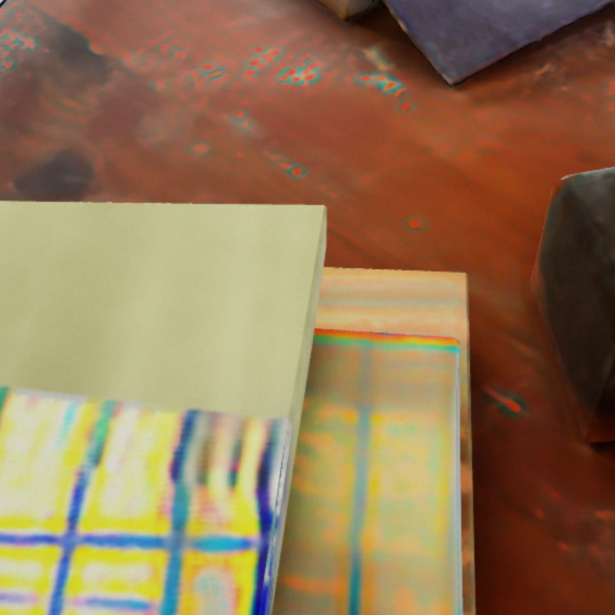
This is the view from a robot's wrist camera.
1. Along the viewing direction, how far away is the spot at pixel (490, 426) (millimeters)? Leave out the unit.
199
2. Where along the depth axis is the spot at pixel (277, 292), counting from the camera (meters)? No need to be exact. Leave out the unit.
0.16
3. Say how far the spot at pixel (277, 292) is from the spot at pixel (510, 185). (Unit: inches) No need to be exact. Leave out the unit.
4
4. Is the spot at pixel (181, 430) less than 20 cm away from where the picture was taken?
Yep.
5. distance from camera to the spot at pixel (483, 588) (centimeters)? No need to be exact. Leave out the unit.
17
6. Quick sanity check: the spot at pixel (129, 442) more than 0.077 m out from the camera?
Yep.
